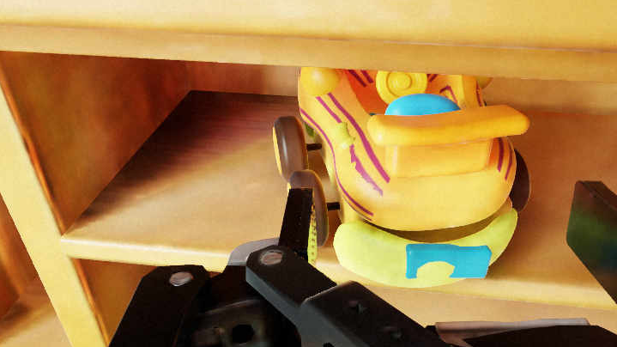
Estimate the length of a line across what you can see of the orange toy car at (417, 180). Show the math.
True size: about 10.0 cm
Opposite edges: (279, 173), (530, 186)
Size in pixels = sqrt((530 - 279)^2 + (186 - 173)^2) = 251 px
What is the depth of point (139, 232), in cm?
21.3
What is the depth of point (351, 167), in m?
0.17
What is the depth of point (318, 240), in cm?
19.6
